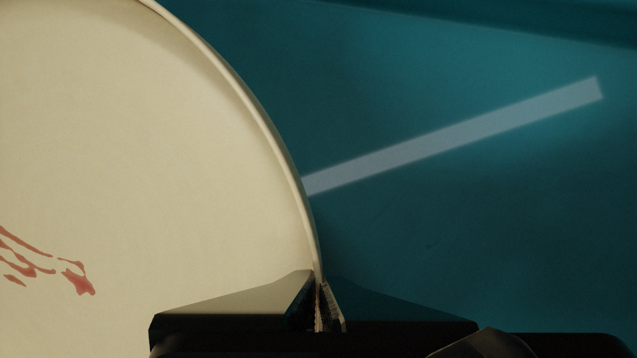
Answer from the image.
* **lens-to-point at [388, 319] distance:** 9.4 cm
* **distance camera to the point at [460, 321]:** 9.3 cm
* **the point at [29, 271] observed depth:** 21.9 cm
